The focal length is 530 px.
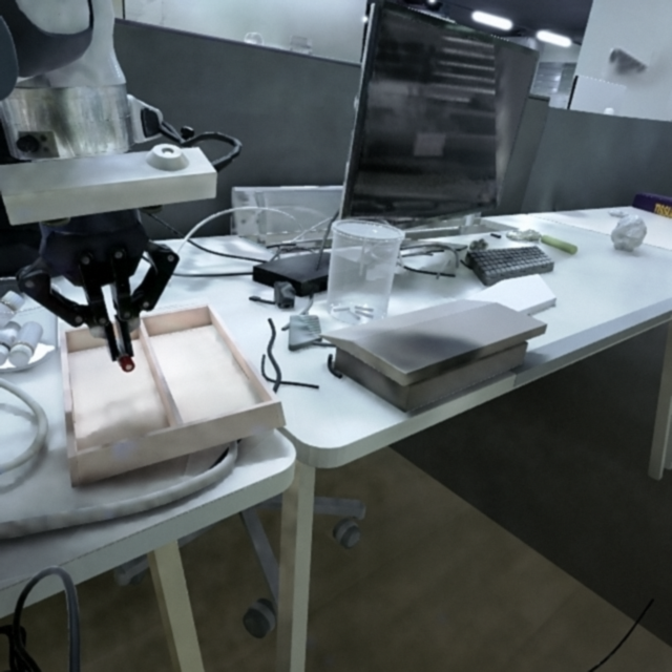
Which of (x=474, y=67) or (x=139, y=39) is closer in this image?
(x=139, y=39)

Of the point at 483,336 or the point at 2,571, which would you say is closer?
the point at 2,571

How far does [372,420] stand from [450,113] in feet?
2.353

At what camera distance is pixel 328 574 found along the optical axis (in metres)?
1.256

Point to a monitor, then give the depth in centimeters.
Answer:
(464, 78), 100.7 centimeters

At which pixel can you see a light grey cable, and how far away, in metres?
[111,508], 0.392 metres

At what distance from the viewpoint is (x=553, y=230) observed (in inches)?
68.82

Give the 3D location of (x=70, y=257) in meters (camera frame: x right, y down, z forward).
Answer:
(-0.215, -0.063, 0.426)

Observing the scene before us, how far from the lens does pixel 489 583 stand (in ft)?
4.217

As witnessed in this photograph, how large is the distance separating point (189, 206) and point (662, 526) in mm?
1578

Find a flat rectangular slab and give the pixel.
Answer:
(422,351)

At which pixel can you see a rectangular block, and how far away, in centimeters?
(391, 391), 59.0 centimeters

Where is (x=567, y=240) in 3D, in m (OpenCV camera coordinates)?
(0.706, -0.290, 1.606)

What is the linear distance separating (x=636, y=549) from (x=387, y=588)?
0.734m

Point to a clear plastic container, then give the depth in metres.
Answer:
(353, 284), 0.770 metres

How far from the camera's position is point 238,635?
1.090m

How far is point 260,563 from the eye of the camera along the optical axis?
3.735ft

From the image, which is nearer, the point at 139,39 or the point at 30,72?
the point at 30,72

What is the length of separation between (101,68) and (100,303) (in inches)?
7.24

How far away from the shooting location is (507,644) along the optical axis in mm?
1140

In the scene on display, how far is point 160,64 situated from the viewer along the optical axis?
99.4 cm

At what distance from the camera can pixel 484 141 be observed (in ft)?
3.796
